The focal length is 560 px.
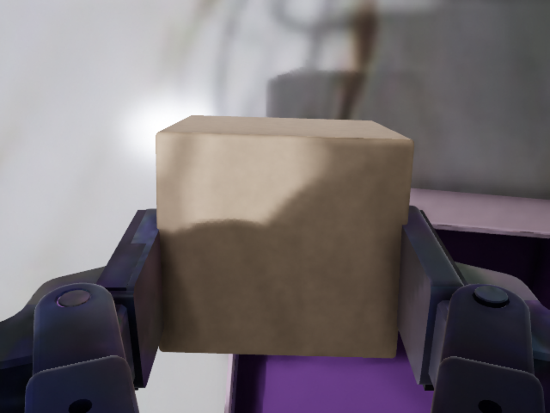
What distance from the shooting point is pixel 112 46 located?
24.8 cm

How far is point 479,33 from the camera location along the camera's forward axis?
0.808ft

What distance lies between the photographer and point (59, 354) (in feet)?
0.247

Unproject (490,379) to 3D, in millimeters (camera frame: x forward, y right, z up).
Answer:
(65, 25, -20)

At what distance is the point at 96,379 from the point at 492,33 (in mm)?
235

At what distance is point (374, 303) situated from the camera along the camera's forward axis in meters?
0.121

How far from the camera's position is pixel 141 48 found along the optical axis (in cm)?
24.8

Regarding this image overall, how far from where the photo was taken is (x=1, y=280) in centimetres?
27.2

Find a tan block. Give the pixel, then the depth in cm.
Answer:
[320, 254], 11.9 cm

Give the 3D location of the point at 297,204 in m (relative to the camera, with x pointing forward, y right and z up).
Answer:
(0.116, 0.005, 0.000)

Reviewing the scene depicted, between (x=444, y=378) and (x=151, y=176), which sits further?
(x=151, y=176)

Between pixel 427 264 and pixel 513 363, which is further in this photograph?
pixel 427 264

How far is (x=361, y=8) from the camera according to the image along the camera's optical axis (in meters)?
0.244

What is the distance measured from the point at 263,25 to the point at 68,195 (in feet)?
0.389

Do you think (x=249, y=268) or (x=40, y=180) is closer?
(x=249, y=268)

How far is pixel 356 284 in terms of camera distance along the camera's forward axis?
0.120 m

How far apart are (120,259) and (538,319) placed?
73 mm

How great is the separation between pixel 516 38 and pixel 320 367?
0.582ft
